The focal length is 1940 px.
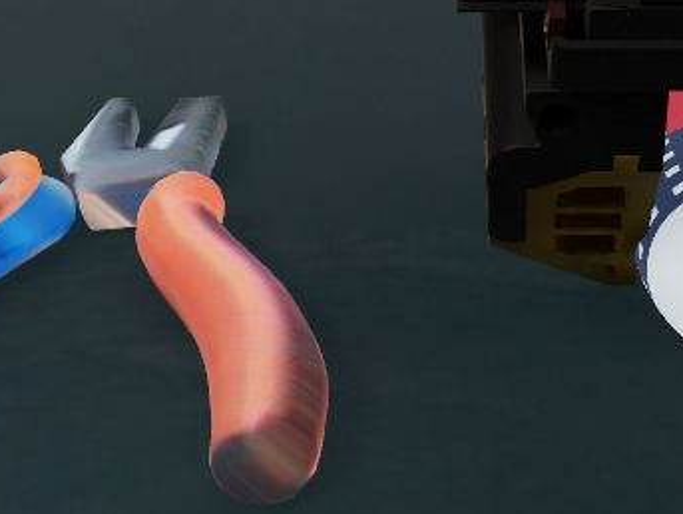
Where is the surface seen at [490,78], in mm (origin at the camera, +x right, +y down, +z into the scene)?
(22, -27, 288)

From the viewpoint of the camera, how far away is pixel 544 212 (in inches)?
11.72

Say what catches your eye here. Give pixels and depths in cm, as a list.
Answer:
- pliers (204,257): 33.4 cm

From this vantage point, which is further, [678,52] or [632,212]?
[632,212]

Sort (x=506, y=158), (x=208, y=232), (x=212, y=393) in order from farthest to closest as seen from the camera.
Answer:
(x=208, y=232)
(x=212, y=393)
(x=506, y=158)

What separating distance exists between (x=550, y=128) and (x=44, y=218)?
12.3cm

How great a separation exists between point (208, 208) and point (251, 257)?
0.075 feet

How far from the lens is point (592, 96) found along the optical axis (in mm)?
268

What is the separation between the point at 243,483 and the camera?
290 millimetres

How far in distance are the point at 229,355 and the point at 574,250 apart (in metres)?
0.059

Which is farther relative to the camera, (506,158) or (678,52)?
(506,158)

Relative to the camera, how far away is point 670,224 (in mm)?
301

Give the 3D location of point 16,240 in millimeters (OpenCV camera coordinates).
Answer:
(-59, -3, 357)

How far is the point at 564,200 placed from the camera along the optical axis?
29.6 centimetres

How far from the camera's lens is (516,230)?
306 millimetres

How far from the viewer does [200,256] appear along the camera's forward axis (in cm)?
33.5

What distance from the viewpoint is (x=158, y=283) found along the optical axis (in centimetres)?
34.2
